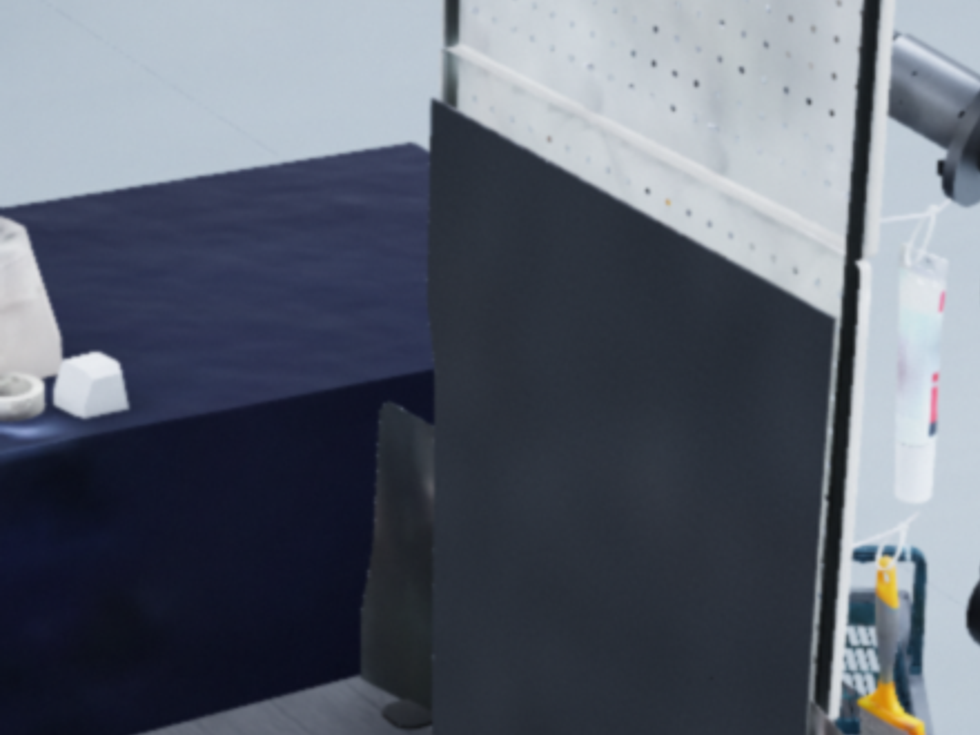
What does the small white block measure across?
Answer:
About 0.08m.
